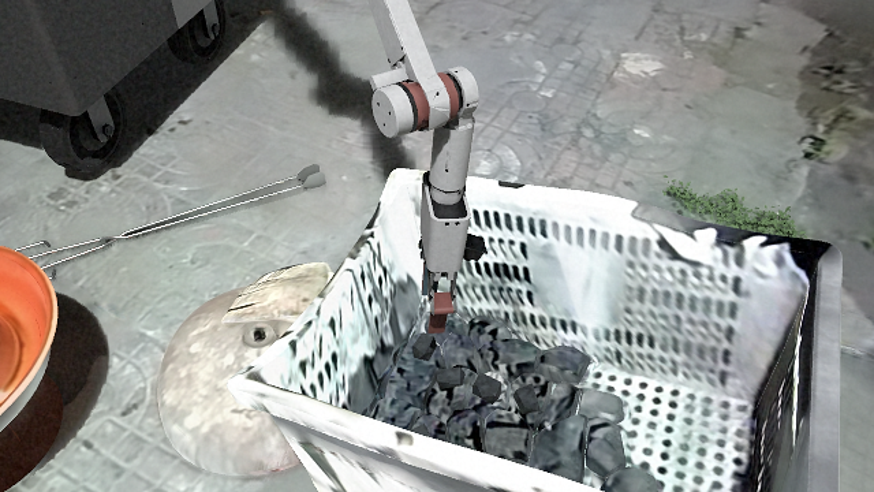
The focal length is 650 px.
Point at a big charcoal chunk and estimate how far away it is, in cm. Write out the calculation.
Location: (505, 428)
Endpoints: (504, 456), (511, 412)
Span in the image = sqrt((511 - 504)**2 + (456 - 412)**2) = 45 px
Physical span ~ 5.4 cm
Distance from the camera = focal length * physical span / span in the image = 650 * 5.4 / 45 = 78.0 cm
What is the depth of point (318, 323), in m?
0.71
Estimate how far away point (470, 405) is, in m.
0.85
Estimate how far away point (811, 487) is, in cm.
48.3
